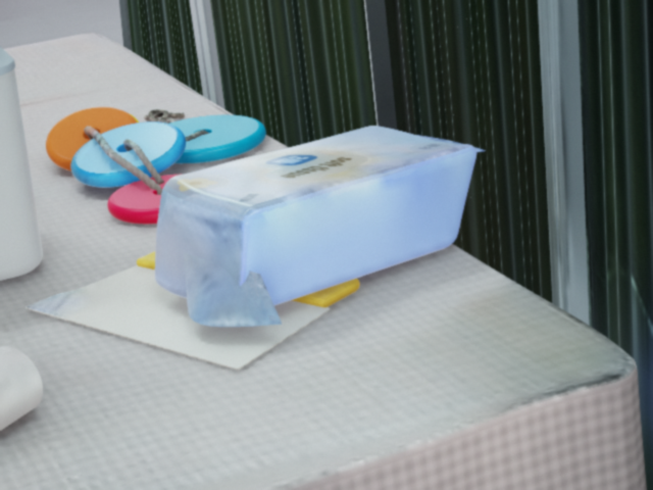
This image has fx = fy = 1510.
### Find which of the point at 224,336 and the colourful discs located at 217,140 lies farther from the camera.
the colourful discs located at 217,140

### I'm wondering how far the colourful discs located at 217,140 is from the tissue pack located at 319,190.
0.378m

### So how far away from us is the point at 432,192 in this picture?
1.103m

### What's the depth to the tissue pack located at 319,190?
1.047m

